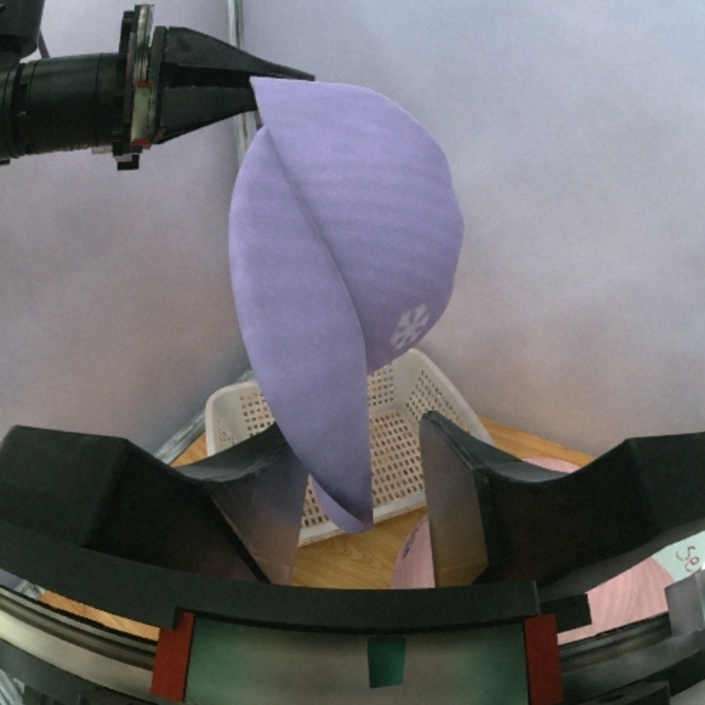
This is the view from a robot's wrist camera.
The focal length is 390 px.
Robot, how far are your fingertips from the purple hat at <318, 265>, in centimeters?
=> Roughly 5.5 centimeters
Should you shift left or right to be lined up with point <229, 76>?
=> Left
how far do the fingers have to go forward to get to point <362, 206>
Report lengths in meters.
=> Roughly 0.046 meters
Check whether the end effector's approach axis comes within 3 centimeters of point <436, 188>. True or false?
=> False
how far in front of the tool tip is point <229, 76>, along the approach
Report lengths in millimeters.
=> Roughly 127 millimeters
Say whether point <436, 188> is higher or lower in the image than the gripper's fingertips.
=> Higher
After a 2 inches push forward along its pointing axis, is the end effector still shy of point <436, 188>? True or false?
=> True
